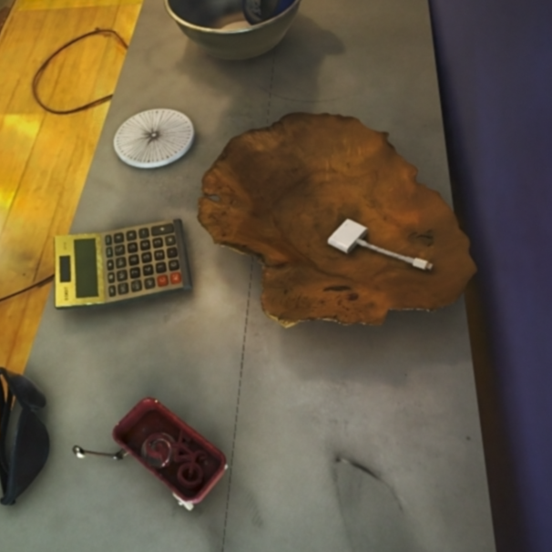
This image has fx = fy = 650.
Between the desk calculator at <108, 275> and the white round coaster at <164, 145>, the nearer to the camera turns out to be the desk calculator.
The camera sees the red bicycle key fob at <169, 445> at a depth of 54.8 cm.
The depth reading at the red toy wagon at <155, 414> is 58.6 cm.
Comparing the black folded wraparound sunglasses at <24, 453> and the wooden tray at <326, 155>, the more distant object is the wooden tray.
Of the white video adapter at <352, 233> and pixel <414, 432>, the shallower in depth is pixel <414, 432>.
